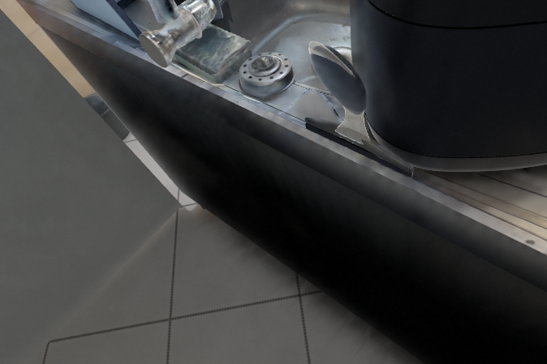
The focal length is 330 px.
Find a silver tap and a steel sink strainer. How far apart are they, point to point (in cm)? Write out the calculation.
Silver tap: at (180, 33), depth ≈ 35.2 cm
Steel sink strainer: at (264, 74), depth ≈ 43.8 cm
Difference in the image plane ≈ 8.3 cm
Depth difference = 43.8 - 35.2 = 8.6 cm
Distance = √(difference in the image plane² + depth difference²) = √(8.3² + 8.6²) = 12.0 cm
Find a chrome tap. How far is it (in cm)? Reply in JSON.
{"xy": [204, 6], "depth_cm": 35.8}
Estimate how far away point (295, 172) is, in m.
0.436
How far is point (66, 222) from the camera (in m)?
1.023
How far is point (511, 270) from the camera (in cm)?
29.5
